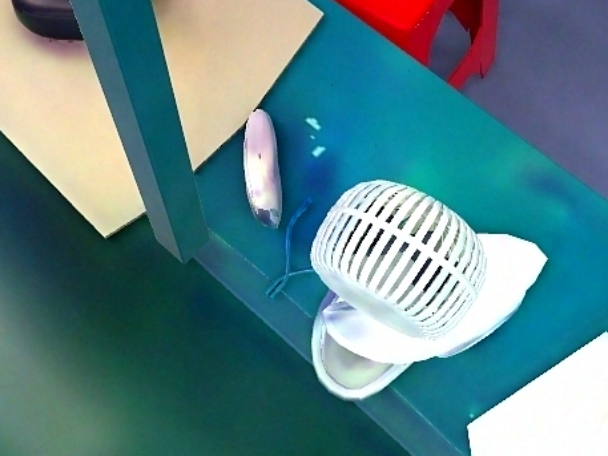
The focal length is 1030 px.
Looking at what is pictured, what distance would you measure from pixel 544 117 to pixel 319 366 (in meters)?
1.13

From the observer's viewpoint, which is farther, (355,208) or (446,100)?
(446,100)

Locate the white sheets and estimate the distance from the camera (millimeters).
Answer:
(552,424), 963 millimeters

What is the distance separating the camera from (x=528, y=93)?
1991 mm

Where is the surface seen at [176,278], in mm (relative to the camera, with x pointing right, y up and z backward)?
(-130, -51, -1039)

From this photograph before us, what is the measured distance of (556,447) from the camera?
0.95 metres

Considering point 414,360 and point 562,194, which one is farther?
point 562,194

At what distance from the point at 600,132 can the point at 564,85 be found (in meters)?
0.12

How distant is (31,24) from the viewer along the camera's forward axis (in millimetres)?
1130

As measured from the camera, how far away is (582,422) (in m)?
0.96

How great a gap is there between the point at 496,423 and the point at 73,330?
42.1 cm

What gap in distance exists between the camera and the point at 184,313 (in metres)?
1.02

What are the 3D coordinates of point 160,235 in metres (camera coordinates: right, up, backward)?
(-0.145, -0.008, -1.028)

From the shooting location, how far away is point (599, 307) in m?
1.01

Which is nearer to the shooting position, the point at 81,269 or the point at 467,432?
the point at 467,432

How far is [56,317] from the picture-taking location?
1.02m

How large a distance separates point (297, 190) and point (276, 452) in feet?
0.90

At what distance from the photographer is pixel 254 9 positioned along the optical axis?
3.800ft
